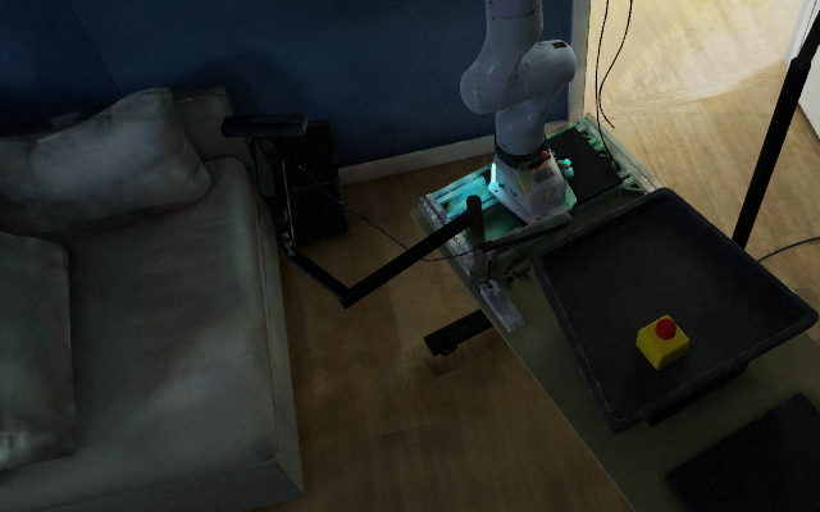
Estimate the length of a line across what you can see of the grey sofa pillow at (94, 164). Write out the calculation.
True span ~ 30.7 cm
Opposite edges: (80, 123), (114, 222)
Apparent span = sqrt((114 - 80)**2 + (222 - 123)**2) = 105 px
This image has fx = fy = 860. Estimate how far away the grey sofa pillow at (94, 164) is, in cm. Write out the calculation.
Distance = focal length * true span / apparent span = 860 * 30.7 / 105 = 251.4 cm
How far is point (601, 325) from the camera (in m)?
1.706
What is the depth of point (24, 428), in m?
2.078
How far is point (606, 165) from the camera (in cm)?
208.2
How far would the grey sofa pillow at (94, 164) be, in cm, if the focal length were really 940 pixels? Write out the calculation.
Distance = focal length * true span / apparent span = 940 * 30.7 / 105 = 274.8 cm
